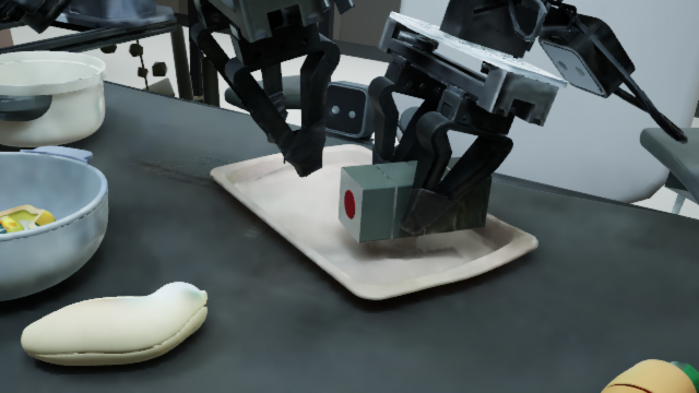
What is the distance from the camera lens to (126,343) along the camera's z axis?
34.6 cm

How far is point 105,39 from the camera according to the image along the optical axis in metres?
0.960

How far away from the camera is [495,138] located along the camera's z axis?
41.9cm

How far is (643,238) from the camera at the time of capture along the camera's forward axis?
0.524 meters

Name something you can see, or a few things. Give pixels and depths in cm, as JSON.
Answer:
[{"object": "banana", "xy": [160, 322], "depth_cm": 35.3}]

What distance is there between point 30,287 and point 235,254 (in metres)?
0.125

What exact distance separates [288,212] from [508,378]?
0.213 meters

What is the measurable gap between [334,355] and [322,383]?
0.024 meters

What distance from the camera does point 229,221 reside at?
1.682 ft

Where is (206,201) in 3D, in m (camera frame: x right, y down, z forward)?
(-0.104, 0.004, 0.540)

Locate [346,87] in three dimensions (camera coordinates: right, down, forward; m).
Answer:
(-0.002, -0.097, 0.661)

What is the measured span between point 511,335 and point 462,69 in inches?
6.37

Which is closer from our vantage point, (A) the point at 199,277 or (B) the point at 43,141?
(A) the point at 199,277

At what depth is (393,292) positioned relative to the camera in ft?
1.361

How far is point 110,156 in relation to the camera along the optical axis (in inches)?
23.99

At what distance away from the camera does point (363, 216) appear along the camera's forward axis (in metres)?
0.442

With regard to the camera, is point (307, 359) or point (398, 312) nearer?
point (307, 359)

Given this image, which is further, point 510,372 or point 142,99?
point 142,99
